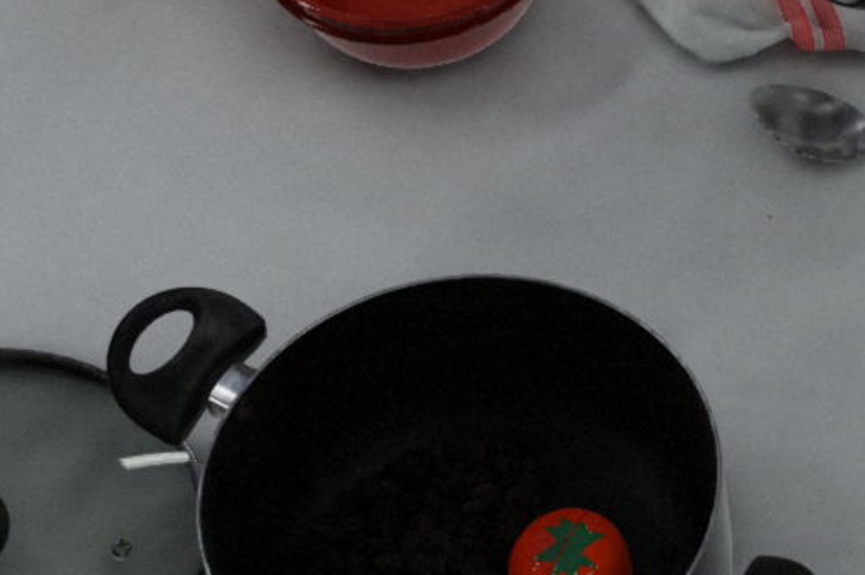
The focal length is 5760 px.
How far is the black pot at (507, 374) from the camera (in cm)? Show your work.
Physical size ≈ 27.2 cm
Edge pixels: (136, 424), (716, 424)
Apparent size = 716 - 136 = 580 px
Depth = focal length × physical size / apparent size = 5760 × 27.2 / 580 = 270.1 cm
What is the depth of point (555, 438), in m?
2.793
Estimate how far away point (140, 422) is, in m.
2.699
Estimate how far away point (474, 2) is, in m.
2.893
